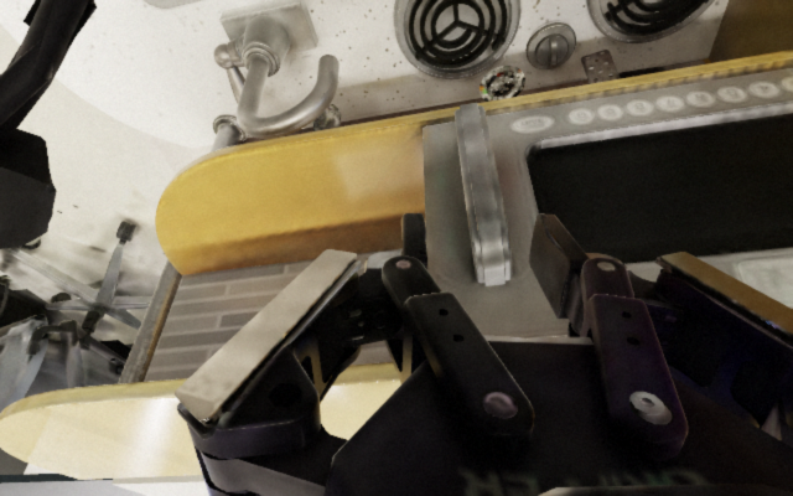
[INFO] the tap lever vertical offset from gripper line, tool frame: Up 0.027 m.
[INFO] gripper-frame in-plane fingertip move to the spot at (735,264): Right 0.115 m and down 0.021 m.
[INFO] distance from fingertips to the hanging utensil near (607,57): 0.383 m.
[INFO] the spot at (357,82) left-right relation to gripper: Left.
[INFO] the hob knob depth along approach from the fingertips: 0.380 m.
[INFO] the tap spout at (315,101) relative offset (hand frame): Left 0.098 m, up 0.010 m and forward 0.223 m.
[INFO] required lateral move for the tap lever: Left.
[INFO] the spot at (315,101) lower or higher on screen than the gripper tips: Higher.
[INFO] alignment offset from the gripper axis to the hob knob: Right 0.141 m and up 0.039 m.
